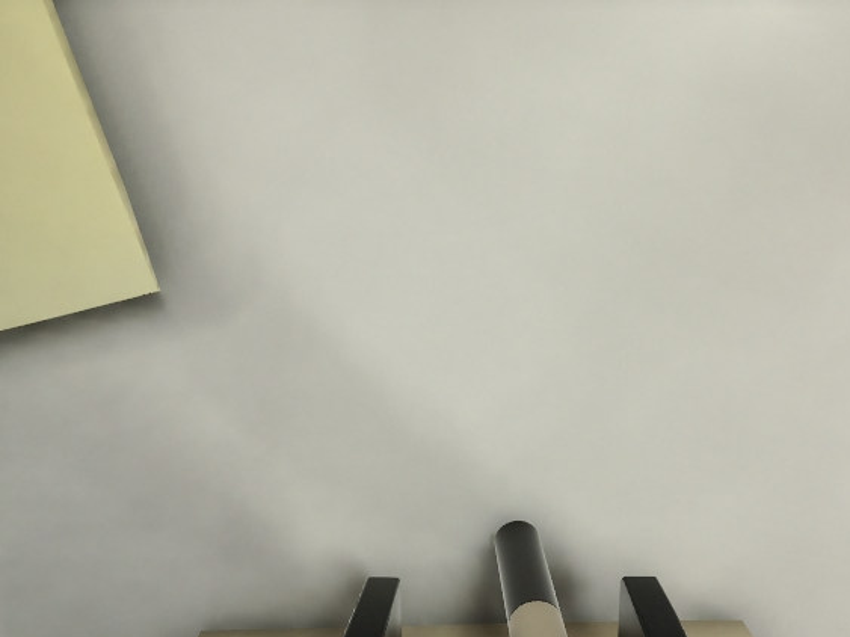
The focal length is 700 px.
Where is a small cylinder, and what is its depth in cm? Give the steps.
Position in the image: (523, 577)
Endpoints: (507, 616), (558, 603)
Span in the image = √((558 − 507)² + (616 − 603)²) = 53 px
Actual span ≈ 1.0 cm
Depth = focal length × actual span / span in the image = 700 × 1.0 / 53 = 13.2 cm
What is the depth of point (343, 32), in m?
0.13
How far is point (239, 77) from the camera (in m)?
0.13
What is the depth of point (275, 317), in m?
0.14
